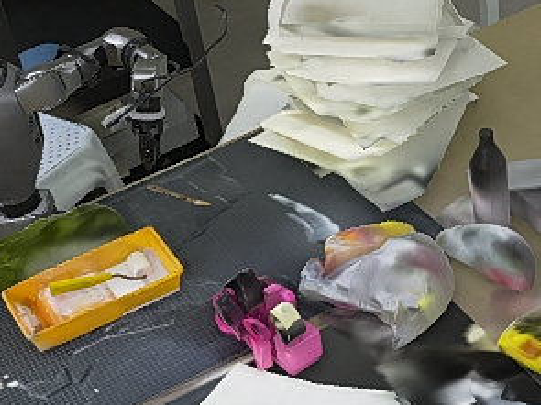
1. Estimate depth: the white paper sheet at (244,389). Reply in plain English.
In this image, the depth of the white paper sheet at (244,389) is roughly 2.10m.
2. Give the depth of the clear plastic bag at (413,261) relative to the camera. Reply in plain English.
In this image, the depth of the clear plastic bag at (413,261) is roughly 2.20m.
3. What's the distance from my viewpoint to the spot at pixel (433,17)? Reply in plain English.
The distance from the camera to the spot at pixel (433,17) is 2.48m.
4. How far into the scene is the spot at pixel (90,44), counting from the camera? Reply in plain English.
The spot at pixel (90,44) lies at roughly 2.52m from the camera.
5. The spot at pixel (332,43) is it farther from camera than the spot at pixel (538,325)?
yes
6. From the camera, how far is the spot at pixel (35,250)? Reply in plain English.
Along the camera's viewing axis, the spot at pixel (35,250) is 2.46m out.
